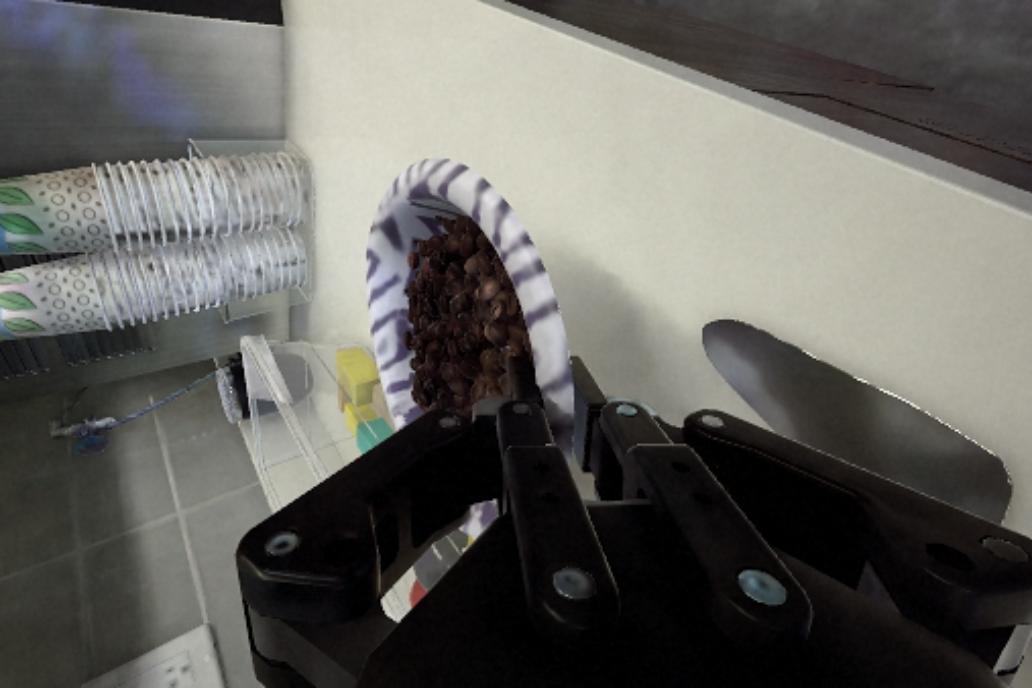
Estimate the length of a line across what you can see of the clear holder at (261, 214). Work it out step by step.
True size ≈ 20.3 cm
Opposite edges: (246, 140), (278, 309)
Size in the image = √((278 - 246)² + (309 - 140)²) = 172 px
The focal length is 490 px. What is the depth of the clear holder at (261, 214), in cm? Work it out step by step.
Depth = focal length × true size / size in the image = 490 × 20.3 / 172 = 57.8 cm
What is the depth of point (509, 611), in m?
0.069
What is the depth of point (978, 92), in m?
0.697
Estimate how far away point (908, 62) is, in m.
0.748
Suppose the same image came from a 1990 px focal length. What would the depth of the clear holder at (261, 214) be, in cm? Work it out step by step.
Depth = focal length × true size / size in the image = 1990 × 20.3 / 172 = 234.9 cm
